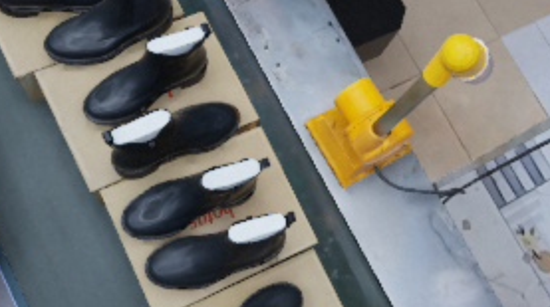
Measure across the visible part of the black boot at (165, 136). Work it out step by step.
Actual size ≈ 24.9 cm
Edge pixels: (111, 158), (236, 108)
Size in pixels = √((236 - 111)² + (158 - 108)²) = 135 px
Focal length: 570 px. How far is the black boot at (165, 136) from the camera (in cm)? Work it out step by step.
Depth = focal length × actual size / size in pixels = 570 × 24.9 / 135 = 105.1 cm
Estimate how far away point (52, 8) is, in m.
1.07
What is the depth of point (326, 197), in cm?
124.3
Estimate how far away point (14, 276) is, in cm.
107.6
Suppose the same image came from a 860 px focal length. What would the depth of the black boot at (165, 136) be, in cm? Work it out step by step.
Depth = focal length × actual size / size in pixels = 860 × 24.9 / 135 = 158.6 cm
